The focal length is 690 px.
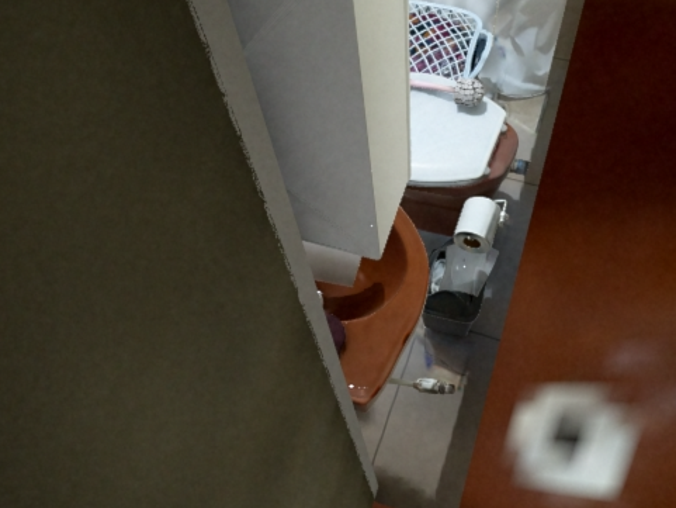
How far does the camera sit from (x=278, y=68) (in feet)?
1.493

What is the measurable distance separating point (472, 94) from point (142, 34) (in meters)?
1.667

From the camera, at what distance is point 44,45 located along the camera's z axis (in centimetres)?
26.9

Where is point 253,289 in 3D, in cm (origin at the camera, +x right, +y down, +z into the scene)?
(-6.9, 2.9, 56.6)

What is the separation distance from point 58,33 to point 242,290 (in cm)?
29.4

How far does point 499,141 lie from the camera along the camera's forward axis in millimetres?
1927

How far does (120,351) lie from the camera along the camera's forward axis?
15.19 inches

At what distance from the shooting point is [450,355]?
2049 millimetres

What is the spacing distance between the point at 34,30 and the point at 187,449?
1.126 ft

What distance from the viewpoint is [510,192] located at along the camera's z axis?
228.2 centimetres

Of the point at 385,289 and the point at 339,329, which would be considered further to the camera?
the point at 385,289

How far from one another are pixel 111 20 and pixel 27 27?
5.2cm

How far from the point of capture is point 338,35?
1.342 feet

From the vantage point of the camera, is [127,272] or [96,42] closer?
[96,42]

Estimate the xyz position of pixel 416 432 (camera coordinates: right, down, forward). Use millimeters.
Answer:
(221, 501, 1957)

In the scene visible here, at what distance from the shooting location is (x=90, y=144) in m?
0.313
